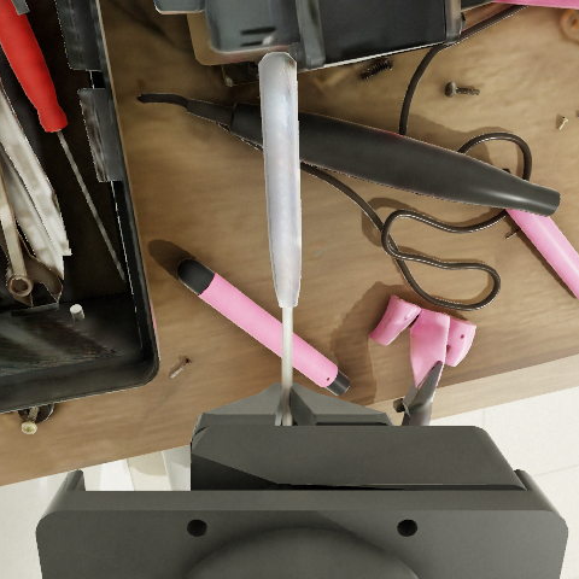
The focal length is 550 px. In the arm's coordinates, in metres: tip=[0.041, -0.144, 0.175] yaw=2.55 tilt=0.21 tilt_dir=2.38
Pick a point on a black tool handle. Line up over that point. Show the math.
Black tool handle: at (382, 168)
Spot straight below the gripper: (227, 268)
Gap right in the picture ≈ 0.090 m
Gap up in the picture ≈ 0.068 m
Picture right, in the arm's axes = (cos(yaw), sin(yaw)) = (cos(2.55), sin(2.55)) = (-0.830, 0.558)
Picture up, in the arm's axes = (-sin(yaw), cos(yaw)) = (-0.558, -0.830)
Move = gap right · picture right + gap up · picture up = 0.090 · (-0.830, 0.558) + 0.068 · (-0.558, -0.830) = (-0.113, -0.006) m
New position = tip + move = (0.041, -0.144) + (-0.113, -0.006) = (-0.072, -0.150) m
Length of the move = √((-0.113)² + (-0.006)²) = 0.113 m
Lined up before moving (within 0.02 m)? 0.113 ≥ 0.02, so no
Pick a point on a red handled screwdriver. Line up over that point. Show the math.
Red handled screwdriver: at (40, 87)
Spot straight below the gripper: (227, 268)
Gap right in the picture ≈ -0.097 m
Gap up in the picture ≈ 0.113 m
Picture right, in the arm's axes = (cos(yaw), sin(yaw)) = (cos(2.55), sin(2.55)) = (-0.830, 0.558)
Picture up, in the arm's axes = (-sin(yaw), cos(yaw)) = (-0.558, -0.830)
Move = gap right · picture right + gap up · picture up = -0.097 · (-0.830, 0.558) + 0.113 · (-0.558, -0.830) = (0.017, -0.148) m
New position = tip + move = (0.041, -0.144) + (0.017, -0.148) = (0.058, -0.292) m
Length of the move = √(0.017² + (-0.148)²) = 0.149 m
Lined up before moving (within 0.02 m)? 0.149 ≥ 0.02, so no
